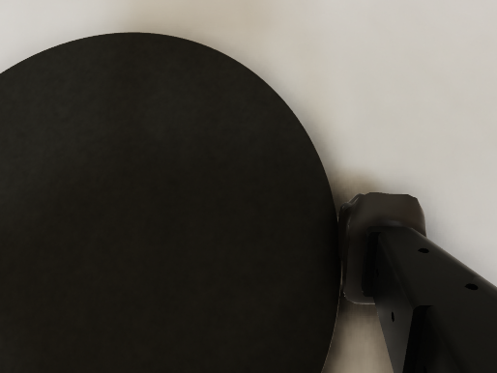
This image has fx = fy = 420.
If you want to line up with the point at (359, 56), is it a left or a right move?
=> Compared with the jaws, the point at (359, 56) is off to the right.
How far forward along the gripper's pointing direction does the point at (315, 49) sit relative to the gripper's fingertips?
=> The axial distance from the jaws to the point at (315, 49) is 29mm.
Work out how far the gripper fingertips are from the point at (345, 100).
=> The point at (345, 100) lies roughly 32mm from the fingertips.
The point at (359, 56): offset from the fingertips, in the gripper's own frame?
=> The fingertips will meet the point at (359, 56) after a gripper-frame move of 20mm right, 29mm up and 26mm forward.
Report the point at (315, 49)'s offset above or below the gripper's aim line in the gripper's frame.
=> In the gripper frame, the vertical correction needed to align with the point at (315, 49) is 30mm up.
